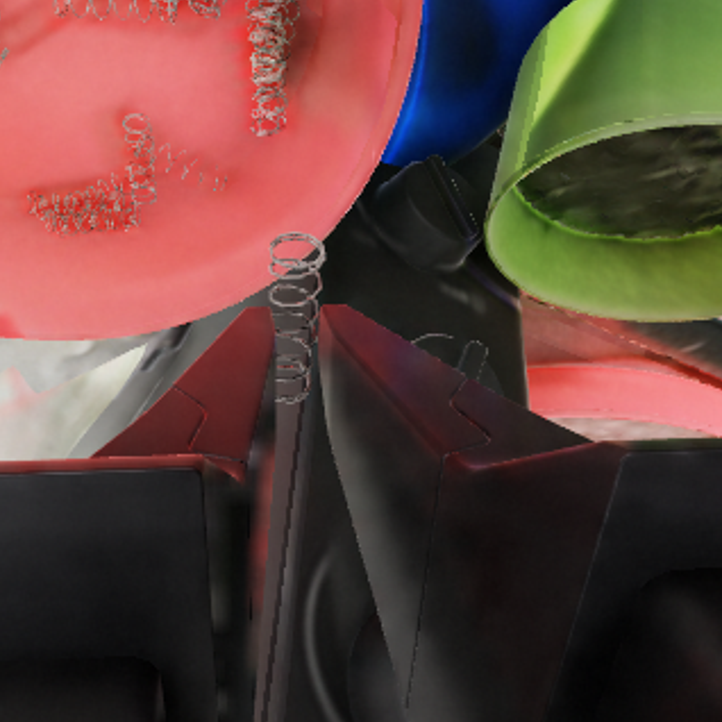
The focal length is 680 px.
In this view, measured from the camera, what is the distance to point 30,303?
0.717ft

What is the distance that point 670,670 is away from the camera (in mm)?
43

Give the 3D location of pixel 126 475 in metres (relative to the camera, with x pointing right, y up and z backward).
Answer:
(-0.013, -0.006, -0.035)

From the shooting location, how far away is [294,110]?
0.608 ft

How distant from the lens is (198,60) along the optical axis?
0.591ft

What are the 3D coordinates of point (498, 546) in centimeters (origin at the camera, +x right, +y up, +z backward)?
(1.0, -1.4, -5.5)

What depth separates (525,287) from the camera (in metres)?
0.273

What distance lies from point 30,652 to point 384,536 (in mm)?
48

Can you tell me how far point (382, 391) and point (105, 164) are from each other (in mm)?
171

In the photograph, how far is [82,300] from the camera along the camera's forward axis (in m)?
0.219

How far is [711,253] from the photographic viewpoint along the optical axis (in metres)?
0.278

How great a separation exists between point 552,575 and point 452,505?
15mm

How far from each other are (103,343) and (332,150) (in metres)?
0.243

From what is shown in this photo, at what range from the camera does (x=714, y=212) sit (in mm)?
270

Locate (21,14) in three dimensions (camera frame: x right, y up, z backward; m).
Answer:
(-0.092, 0.094, -0.165)

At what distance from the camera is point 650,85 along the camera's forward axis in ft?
0.646

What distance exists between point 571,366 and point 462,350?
0.129 m
